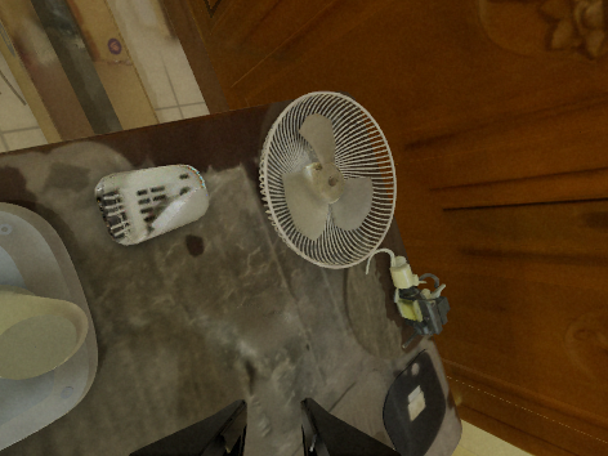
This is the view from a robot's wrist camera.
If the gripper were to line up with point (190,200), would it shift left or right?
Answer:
left
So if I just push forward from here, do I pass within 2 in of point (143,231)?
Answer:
No.
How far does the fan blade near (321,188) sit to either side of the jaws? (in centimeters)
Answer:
4 right
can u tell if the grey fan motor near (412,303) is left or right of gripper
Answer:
right
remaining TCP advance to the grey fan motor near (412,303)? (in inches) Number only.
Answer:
11
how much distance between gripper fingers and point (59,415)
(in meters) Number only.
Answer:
0.16
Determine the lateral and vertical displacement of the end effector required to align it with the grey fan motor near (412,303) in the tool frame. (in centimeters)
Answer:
18 right / 2 down
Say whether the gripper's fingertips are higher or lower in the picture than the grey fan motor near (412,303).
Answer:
Lower.
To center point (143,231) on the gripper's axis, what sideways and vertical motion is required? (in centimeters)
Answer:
12 left / 9 up
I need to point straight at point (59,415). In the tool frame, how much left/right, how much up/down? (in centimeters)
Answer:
15 left / 3 down
